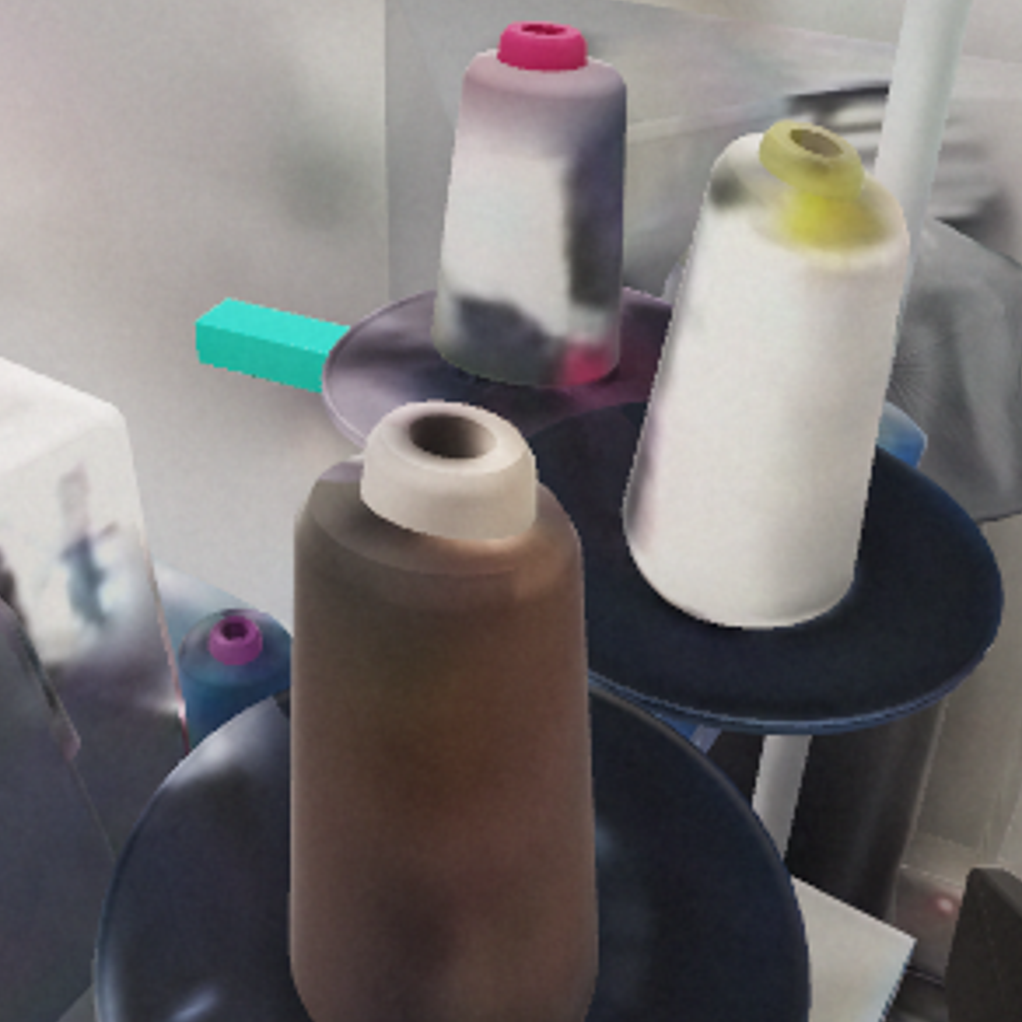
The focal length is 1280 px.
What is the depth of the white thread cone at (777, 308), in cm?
32.3
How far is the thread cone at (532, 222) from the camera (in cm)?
43.3
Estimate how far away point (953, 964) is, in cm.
10.9
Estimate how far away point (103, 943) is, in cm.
24.8
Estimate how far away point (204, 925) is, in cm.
25.3
